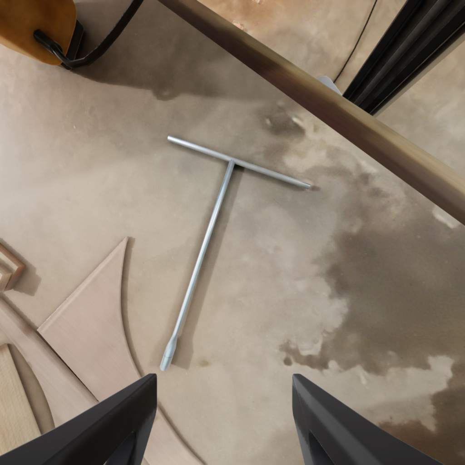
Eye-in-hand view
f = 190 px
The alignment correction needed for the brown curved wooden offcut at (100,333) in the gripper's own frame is 19.2 cm to the left and 9.4 cm down.
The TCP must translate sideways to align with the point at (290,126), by 7.5 cm to the right.
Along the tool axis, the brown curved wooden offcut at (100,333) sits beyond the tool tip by 21.0 cm.
